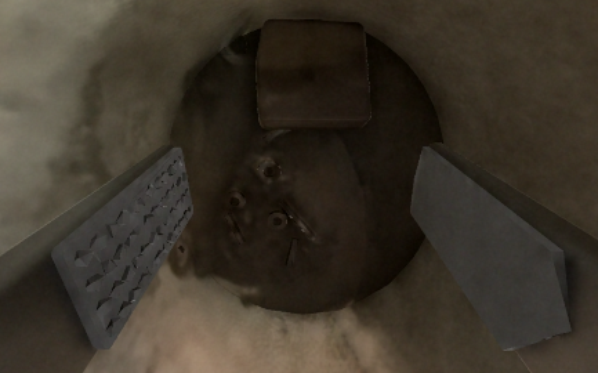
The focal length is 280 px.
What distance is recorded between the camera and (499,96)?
0.108 metres

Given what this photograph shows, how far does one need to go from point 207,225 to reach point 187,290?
37 millimetres

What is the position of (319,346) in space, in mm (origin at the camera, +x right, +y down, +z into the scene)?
(10, 85, 154)

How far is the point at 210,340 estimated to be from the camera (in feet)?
0.460

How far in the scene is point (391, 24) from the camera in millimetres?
131

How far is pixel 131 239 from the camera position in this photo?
60 mm

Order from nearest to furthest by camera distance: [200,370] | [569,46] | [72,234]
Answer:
[72,234]
[569,46]
[200,370]

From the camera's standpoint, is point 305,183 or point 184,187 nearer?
point 184,187

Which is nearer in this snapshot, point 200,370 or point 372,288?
point 200,370

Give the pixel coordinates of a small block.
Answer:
(294,90)

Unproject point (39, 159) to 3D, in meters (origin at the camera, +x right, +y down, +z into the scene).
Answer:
(-0.081, -0.009, 0.083)

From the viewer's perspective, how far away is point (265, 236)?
6.67 inches

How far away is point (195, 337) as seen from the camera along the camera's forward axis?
137 mm

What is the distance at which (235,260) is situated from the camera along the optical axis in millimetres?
170

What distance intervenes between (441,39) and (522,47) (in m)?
0.038

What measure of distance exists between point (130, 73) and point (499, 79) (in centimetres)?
13.9

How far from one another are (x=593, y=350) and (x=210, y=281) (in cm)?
16.1

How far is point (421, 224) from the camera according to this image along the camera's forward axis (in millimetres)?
89
